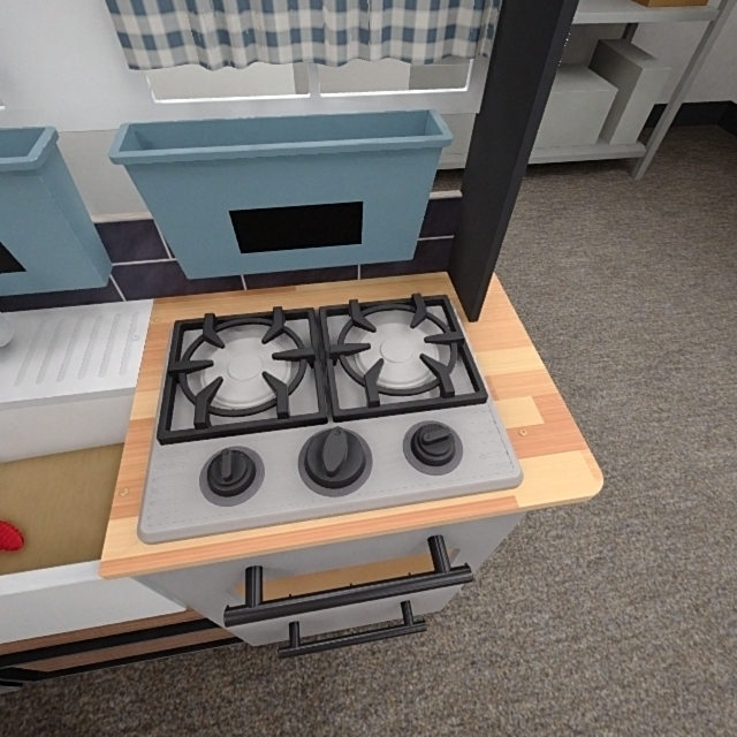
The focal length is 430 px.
the knob at pixel (227, 479) distance to camera (centimetres)	30.7
the surface at (149, 445) distance to camera (centimetres)	35.7
the surface at (721, 340) distance to camera (centimetres)	117.8
